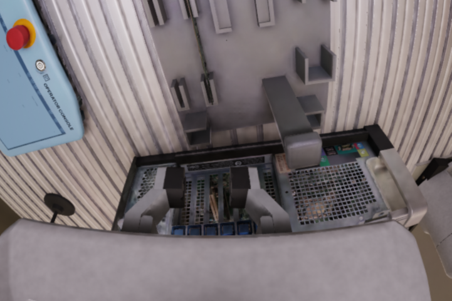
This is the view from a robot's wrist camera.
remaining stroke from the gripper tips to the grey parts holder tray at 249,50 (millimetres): 184
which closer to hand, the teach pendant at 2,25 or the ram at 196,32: ram
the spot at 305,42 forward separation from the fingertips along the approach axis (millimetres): 183
